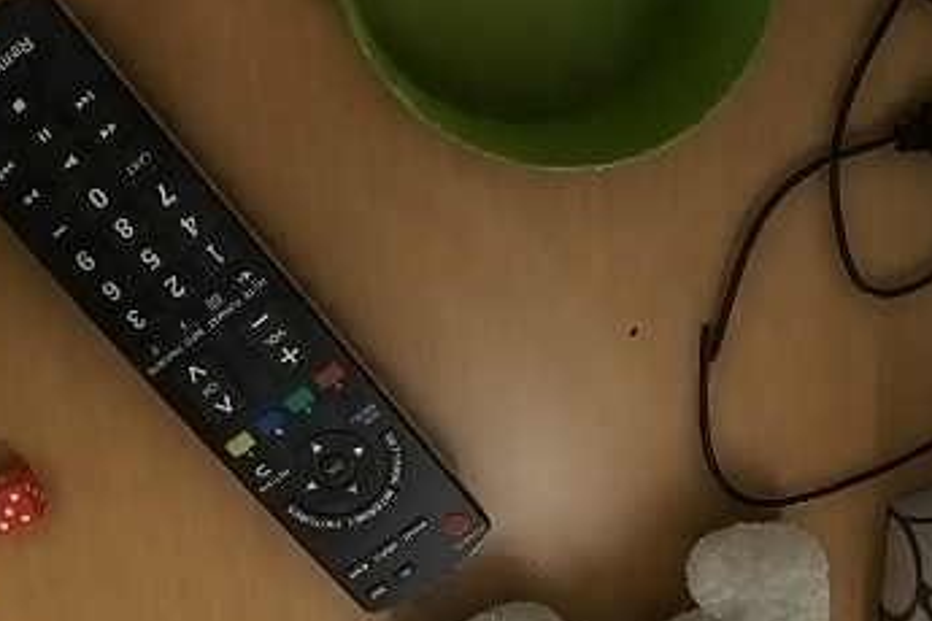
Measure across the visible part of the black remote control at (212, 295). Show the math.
Physical span ≈ 4.9 cm
Edge pixels: (131, 364), (267, 250)
Span in the image = √((267 − 131)² + (364 − 250)²) = 177 px
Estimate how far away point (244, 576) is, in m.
0.326
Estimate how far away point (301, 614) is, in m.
0.333
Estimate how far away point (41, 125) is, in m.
0.244
